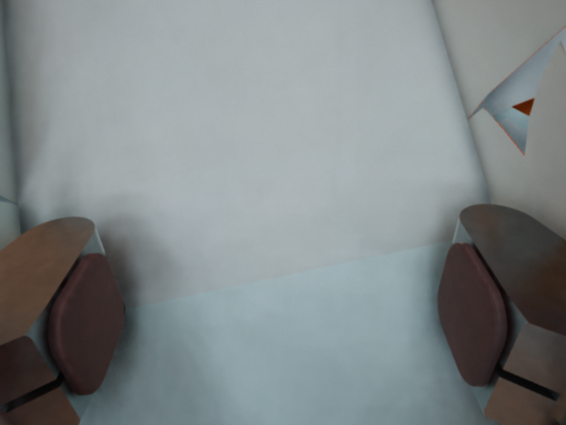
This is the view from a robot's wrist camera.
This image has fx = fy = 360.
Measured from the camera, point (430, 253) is 13.0 centimetres away.
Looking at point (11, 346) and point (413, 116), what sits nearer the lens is point (11, 346).
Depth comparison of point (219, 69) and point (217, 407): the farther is point (219, 69).
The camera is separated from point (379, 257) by 13.0 centimetres.
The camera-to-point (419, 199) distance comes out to 13.4 centimetres.
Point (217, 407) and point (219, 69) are 12.2 centimetres apart.
